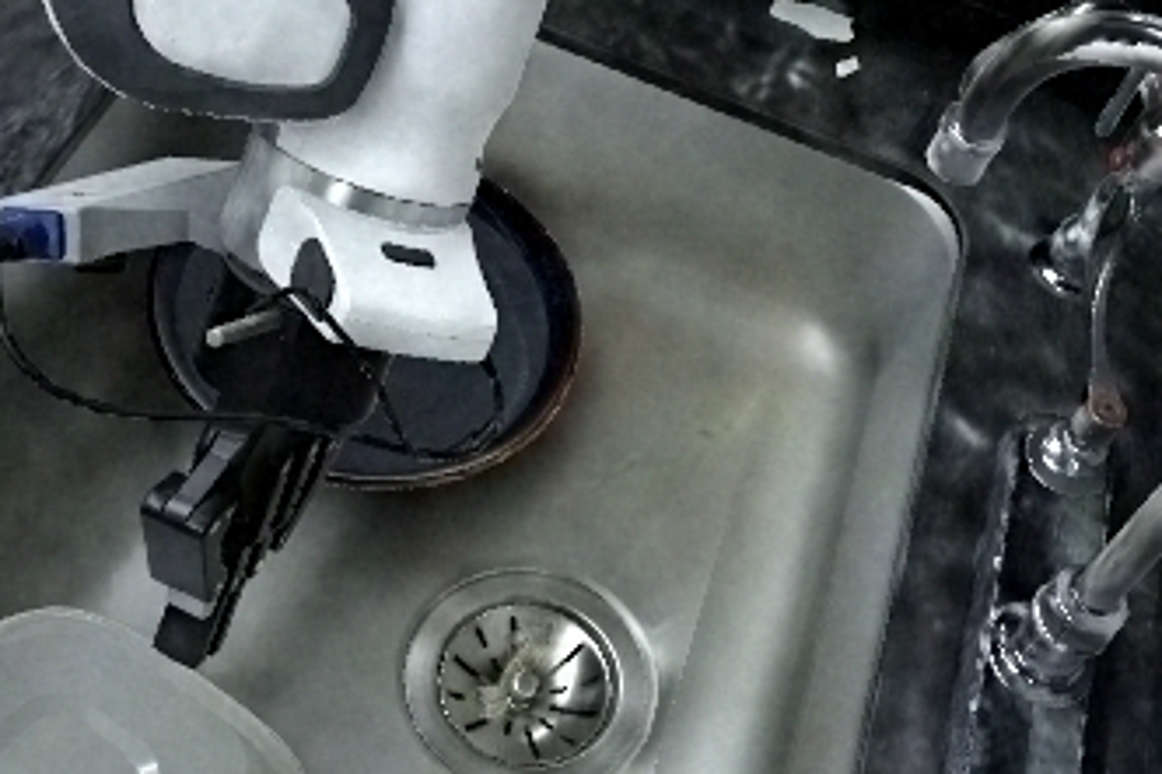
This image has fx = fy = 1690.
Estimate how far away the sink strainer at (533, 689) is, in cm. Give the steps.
Actual span ≈ 8.2 cm
Edge pixels: (448, 647), (601, 723)
Apparent span = sqrt((601 - 448)^2 + (723 - 647)^2) = 171 px
Distance from the camera = focal length * actual span / apparent span = 1690 * 8.2 / 171 = 81.0 cm
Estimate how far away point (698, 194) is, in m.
0.922
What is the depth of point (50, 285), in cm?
79.0
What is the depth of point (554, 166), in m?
0.930
